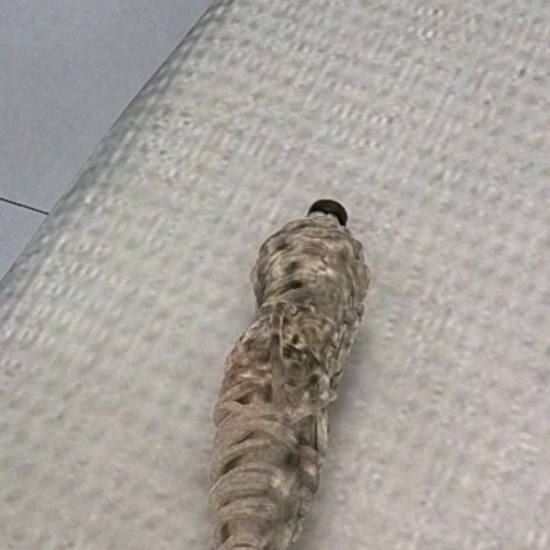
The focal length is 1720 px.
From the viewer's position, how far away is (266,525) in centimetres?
52.1

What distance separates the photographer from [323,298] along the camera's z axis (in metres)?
0.563

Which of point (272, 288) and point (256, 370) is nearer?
point (256, 370)

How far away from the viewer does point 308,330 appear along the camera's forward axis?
557mm

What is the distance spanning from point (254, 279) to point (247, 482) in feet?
0.322

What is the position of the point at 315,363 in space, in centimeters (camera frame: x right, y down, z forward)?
(1.3, 2.8, 53.9)

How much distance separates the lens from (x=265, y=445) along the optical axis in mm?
527

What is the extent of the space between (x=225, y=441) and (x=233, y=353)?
3.1cm

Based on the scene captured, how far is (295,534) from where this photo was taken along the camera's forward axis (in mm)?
528

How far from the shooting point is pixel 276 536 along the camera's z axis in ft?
1.717

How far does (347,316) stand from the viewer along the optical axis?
0.568 metres

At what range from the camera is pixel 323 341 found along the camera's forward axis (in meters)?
0.560

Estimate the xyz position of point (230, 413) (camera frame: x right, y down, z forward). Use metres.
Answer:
(-0.014, 0.043, 0.537)

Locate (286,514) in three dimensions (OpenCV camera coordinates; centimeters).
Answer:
(0.3, 7.3, 52.4)

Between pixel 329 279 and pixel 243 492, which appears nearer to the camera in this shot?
pixel 243 492

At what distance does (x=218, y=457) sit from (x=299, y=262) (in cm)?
7.2

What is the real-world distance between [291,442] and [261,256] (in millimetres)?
88

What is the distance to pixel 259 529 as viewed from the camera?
0.520m

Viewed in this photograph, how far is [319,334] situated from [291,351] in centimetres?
2.6

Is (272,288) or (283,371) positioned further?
(272,288)
